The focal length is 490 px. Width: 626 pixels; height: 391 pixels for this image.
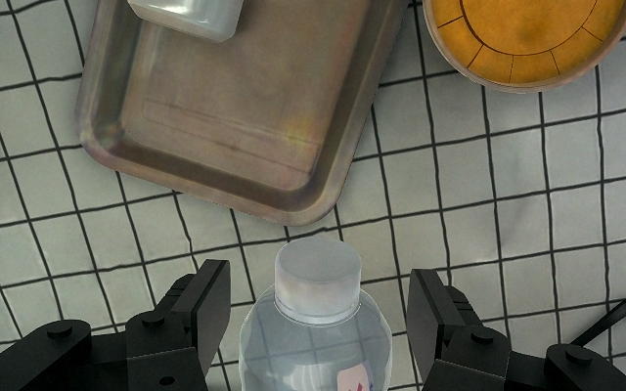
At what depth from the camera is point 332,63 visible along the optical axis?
0.32 m

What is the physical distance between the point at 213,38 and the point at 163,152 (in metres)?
0.10

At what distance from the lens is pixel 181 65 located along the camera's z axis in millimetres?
327

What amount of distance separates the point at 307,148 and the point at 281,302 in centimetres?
18.2

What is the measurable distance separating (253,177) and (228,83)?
0.07 metres

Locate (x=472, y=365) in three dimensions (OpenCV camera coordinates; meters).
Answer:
(0.032, 0.034, 0.098)

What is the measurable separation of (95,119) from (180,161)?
0.06 meters

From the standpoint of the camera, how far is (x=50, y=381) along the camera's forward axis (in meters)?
0.09

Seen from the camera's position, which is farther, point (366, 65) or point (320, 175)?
point (320, 175)

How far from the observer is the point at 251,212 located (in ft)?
1.11

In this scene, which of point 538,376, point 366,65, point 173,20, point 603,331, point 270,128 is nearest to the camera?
point 538,376

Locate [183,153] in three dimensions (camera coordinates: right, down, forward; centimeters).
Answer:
(-9.1, -2.9, 34.1)

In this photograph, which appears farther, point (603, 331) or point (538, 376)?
point (603, 331)

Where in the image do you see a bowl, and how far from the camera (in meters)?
[616,32], 0.268 meters

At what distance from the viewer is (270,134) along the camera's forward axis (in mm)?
336

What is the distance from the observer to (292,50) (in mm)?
322

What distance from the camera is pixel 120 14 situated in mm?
311

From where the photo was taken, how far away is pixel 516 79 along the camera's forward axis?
286 millimetres
